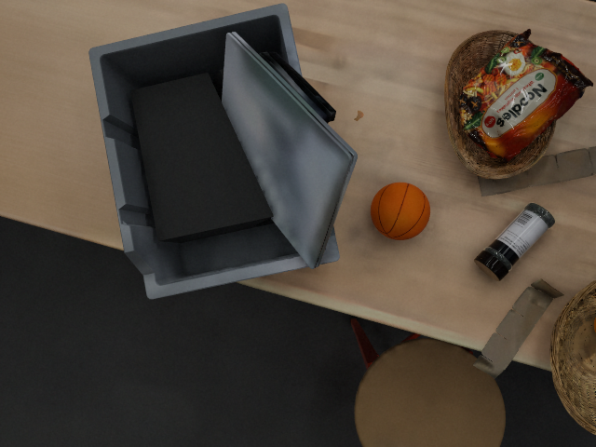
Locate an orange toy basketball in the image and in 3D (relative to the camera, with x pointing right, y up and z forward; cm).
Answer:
[411,207], at (16.4, 2.4, 69.2)

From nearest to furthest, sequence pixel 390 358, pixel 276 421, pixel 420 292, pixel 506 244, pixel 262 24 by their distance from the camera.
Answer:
pixel 262 24
pixel 506 244
pixel 420 292
pixel 390 358
pixel 276 421

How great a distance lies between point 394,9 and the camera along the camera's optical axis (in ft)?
2.619

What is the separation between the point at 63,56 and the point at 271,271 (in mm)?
539

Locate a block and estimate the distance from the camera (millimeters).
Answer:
(178,157), 688 millimeters

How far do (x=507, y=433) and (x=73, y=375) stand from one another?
160.8 cm

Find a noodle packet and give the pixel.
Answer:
(526, 81)

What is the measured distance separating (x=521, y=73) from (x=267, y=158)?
15.50 inches

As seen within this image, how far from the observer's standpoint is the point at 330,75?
2.616ft

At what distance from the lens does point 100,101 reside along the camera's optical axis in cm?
64.1

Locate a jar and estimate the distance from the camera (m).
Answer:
(507, 241), 0.719 m

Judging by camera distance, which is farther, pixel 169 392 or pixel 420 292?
pixel 169 392

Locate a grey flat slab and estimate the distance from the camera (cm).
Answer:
(296, 137), 56.8 cm

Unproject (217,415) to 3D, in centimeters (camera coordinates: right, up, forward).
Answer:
(-29.7, -70.9, 176.7)

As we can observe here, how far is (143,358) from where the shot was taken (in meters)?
1.801

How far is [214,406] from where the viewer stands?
5.808 feet

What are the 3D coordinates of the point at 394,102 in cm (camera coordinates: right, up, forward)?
(15.9, 19.8, 78.8)

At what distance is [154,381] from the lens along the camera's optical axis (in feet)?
5.881

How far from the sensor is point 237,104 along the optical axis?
0.661m

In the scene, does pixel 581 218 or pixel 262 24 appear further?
pixel 581 218

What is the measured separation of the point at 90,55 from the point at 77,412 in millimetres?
1588

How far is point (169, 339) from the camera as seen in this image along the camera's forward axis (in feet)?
5.906
